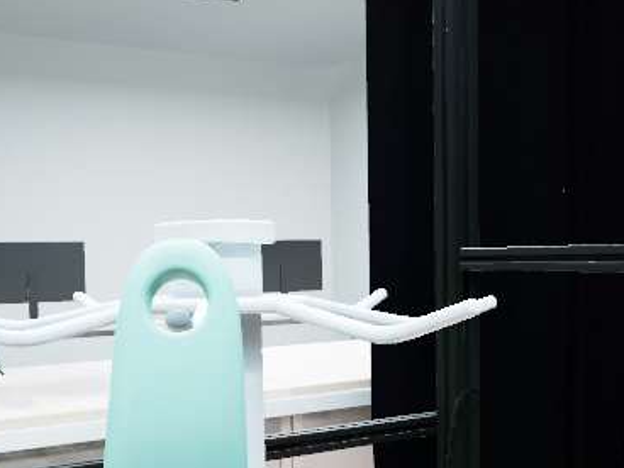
[request] camera to the surface at (612,29) longer than camera to the surface at (187,443)?
(A) No
(B) Yes
[reply] B
[request] How far from the camera would you say the surface at (248,287) is?
(A) 0.14 metres
(B) 0.04 metres
(C) 0.07 metres
(D) 0.02 metres
[reply] A
[request] Can you measure the surface at (612,29) to the surface at (597,126)?
(A) 0.20 metres
(B) 0.13 metres
(C) 0.09 metres
(D) 0.06 metres
[reply] A
[request] What distance is the surface at (611,206) from the camera at?
(A) 1.56 metres
(B) 3.16 metres
(C) 6.42 metres
[reply] A
[request] Let me check the distance from the surface at (428,56) to the surface at (409,239).
(A) 0.74 metres
(B) 2.77 metres
(C) 0.38 metres
(D) 1.43 metres
[reply] C
[request] Estimate the camera's range to the surface at (597,126).
(A) 0.88 metres
(B) 1.58 metres
[reply] B
[request] Estimate depth: the surface at (409,239).
(A) 2.26 metres
(B) 1.50 metres
(C) 3.40 metres
(D) 1.00 metres
[reply] B
[request] Give the depth of the surface at (428,56) relative to the camera.
(A) 0.45 metres
(B) 1.54 metres
(C) 0.25 metres
(D) 0.84 metres
[reply] B
